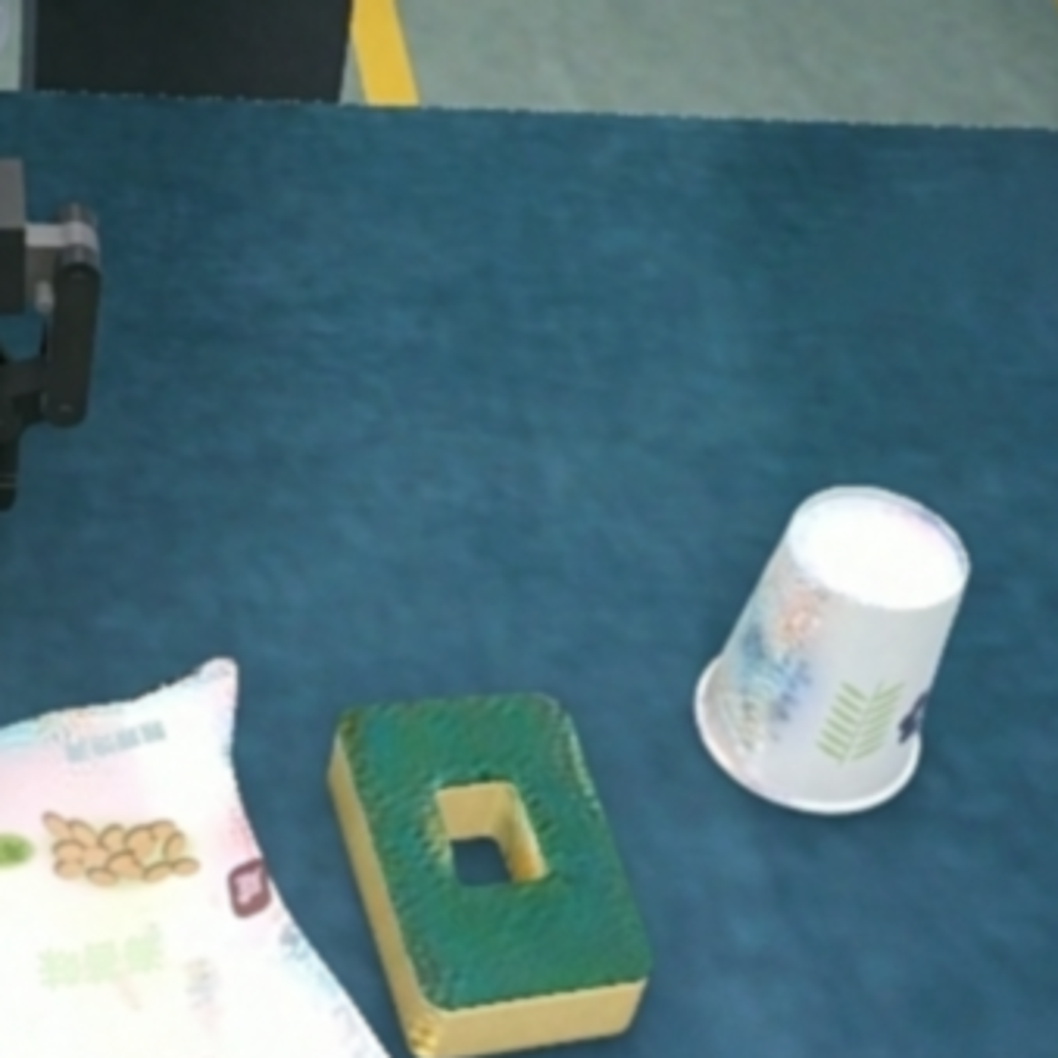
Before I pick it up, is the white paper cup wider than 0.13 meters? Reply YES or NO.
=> NO
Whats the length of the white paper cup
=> approximately 0.103 meters
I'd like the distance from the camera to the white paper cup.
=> approximately 0.709 meters
